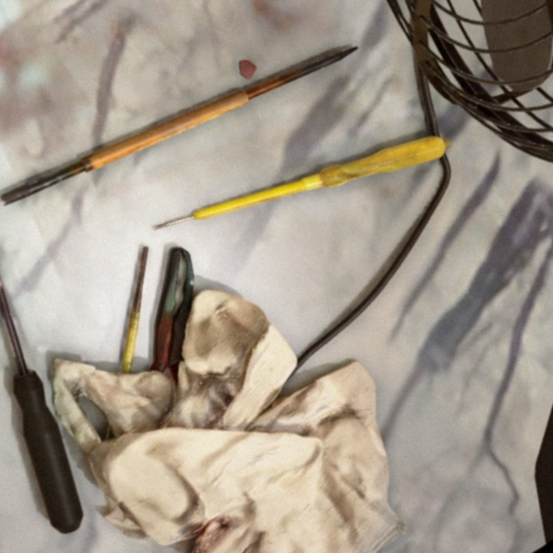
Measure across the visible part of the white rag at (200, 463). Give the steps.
True size ≈ 22.8 cm
Edge pixels: (106, 507), (374, 383)
Size in the image = √((374 − 106)² + (507 − 383)²) = 295 px
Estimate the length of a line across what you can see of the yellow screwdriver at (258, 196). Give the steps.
True size ≈ 23.6 cm
Edge pixels: (152, 227), (450, 142)
Size in the image = √((450 − 152)² + (227 − 142)²) = 310 px
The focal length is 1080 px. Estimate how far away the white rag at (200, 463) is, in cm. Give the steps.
Distance from the camera = focal length × true size ÷ size in the image = 1080 × 22.8 ÷ 295 = 83.5 cm
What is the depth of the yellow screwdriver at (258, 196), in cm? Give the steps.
Distance from the camera = focal length × true size ÷ size in the image = 1080 × 23.6 ÷ 310 = 82.2 cm
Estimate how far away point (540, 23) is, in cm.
49.0
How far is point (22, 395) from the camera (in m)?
0.74
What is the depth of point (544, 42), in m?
0.49
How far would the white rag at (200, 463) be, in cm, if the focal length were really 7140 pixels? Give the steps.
Distance from the camera = focal length × true size ÷ size in the image = 7140 × 22.8 ÷ 295 = 551.8 cm
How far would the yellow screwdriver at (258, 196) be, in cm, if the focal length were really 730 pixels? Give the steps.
Distance from the camera = focal length × true size ÷ size in the image = 730 × 23.6 ÷ 310 = 55.6 cm
